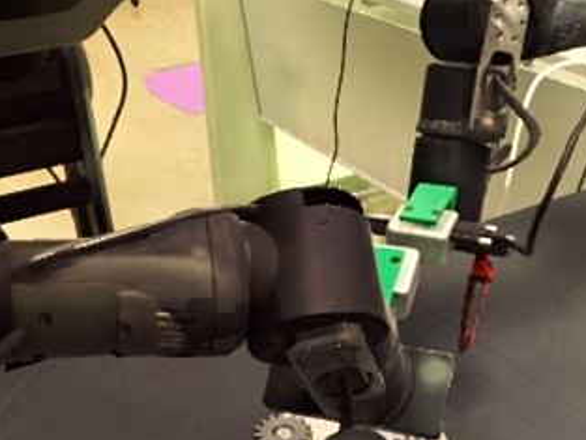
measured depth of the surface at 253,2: 2.580 meters
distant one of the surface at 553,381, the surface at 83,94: the surface at 83,94
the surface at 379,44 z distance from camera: 2.180 meters
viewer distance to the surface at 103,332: 0.375 meters
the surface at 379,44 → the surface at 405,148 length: 0.247 meters
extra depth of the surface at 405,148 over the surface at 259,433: 1.591 meters
